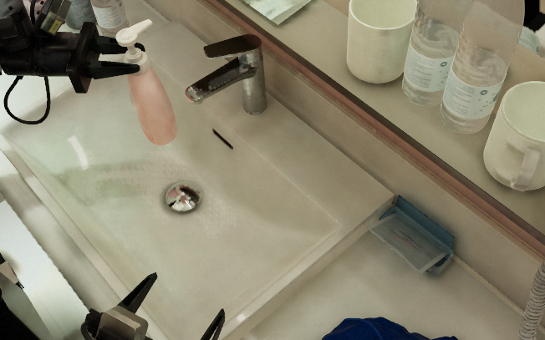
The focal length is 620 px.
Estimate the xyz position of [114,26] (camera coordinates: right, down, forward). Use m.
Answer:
(-0.330, -0.299, 1.280)

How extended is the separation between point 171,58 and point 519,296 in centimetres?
74.4

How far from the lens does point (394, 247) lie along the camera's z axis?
2.997 feet

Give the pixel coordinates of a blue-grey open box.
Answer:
(400, 205)

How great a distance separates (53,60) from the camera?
0.898 metres

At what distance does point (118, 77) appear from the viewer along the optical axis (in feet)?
3.967

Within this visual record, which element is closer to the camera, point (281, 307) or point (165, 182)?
point (281, 307)

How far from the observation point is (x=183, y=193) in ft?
3.697

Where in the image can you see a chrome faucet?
(257, 103)

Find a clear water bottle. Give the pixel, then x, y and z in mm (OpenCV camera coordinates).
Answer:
[489,12], at (207, -151, 596)

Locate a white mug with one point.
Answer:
(523,124)

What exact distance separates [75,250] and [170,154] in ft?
0.883

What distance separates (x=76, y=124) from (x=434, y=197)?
2.213 feet

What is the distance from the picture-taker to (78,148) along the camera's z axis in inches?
46.03

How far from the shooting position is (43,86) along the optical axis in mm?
1251

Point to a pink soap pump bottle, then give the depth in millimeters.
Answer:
(150, 101), 931 millimeters

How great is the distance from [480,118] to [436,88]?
0.199 ft

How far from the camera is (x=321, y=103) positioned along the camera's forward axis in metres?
1.040

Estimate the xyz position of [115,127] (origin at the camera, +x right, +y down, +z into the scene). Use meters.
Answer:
(-0.306, -0.083, 1.201)

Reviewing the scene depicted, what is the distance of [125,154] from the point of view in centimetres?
118.6

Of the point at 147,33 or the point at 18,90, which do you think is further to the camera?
the point at 147,33
